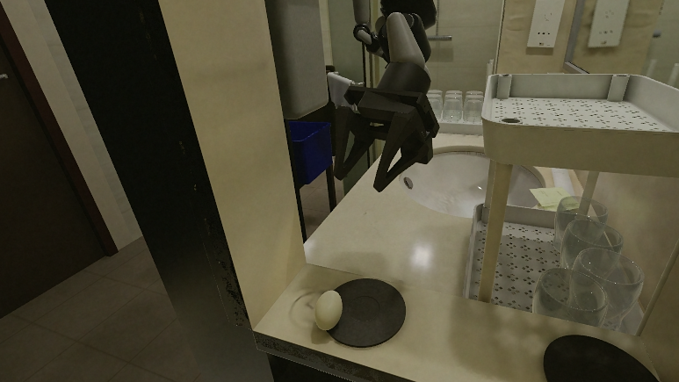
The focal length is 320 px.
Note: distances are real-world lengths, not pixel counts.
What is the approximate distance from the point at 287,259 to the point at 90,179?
1.913 m

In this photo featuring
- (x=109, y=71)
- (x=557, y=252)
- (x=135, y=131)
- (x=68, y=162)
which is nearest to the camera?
(x=109, y=71)

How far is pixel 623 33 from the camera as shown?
56.4 cm

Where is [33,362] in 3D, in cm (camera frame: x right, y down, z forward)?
(-116.0, 65.4, 141.1)

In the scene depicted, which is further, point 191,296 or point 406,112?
point 191,296

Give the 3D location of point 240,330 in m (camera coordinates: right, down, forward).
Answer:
(-0.107, 0.155, 0.381)

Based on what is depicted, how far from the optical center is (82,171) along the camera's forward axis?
1809mm

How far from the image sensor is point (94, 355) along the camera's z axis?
1.403 meters

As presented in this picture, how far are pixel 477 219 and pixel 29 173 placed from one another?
1979 millimetres

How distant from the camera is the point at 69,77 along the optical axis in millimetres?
1696

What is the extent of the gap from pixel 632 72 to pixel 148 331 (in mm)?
1818

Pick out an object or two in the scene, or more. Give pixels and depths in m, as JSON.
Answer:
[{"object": "yellow-green sachets", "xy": [547, 199], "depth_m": 0.626}, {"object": "black coaster", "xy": [593, 365], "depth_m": 0.263}, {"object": "dark grey round coaster", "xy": [380, 313], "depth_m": 0.343}, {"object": "cream soap bar", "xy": [327, 302], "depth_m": 0.329}]

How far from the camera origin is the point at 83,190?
181.1 centimetres

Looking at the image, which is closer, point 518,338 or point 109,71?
point 109,71

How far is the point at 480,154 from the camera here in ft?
3.218

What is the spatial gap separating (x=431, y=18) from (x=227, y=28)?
0.268 metres

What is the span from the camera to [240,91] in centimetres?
28.4

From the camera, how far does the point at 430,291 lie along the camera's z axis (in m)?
0.364
